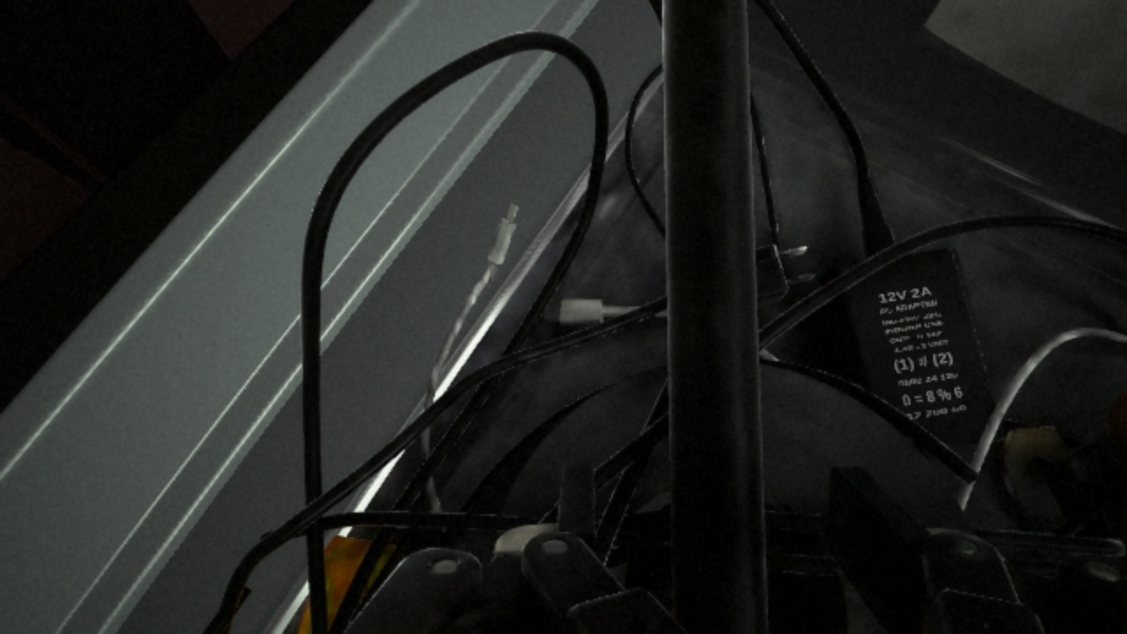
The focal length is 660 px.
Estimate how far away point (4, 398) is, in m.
0.313
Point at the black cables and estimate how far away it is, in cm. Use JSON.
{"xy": [909, 300], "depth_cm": 27.0}
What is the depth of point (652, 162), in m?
0.340
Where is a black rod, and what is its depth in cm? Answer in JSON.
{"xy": [698, 263], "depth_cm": 17.8}
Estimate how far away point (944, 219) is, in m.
0.326
